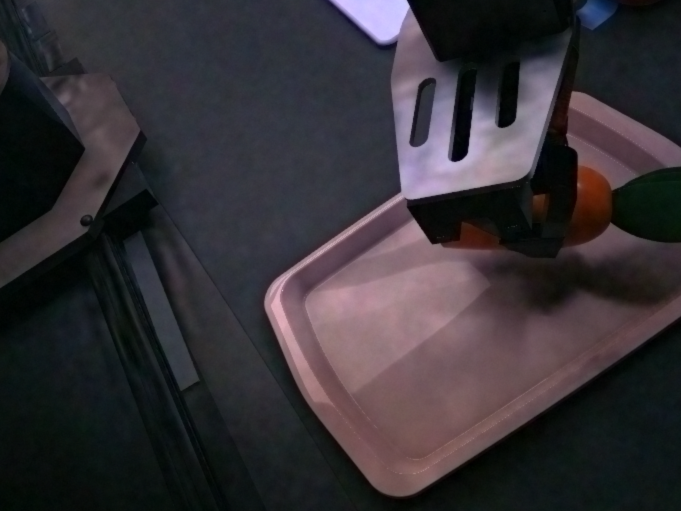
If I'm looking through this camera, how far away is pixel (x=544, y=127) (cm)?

23

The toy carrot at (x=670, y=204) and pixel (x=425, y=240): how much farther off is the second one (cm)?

8

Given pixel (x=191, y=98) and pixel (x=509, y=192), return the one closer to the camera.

pixel (x=509, y=192)

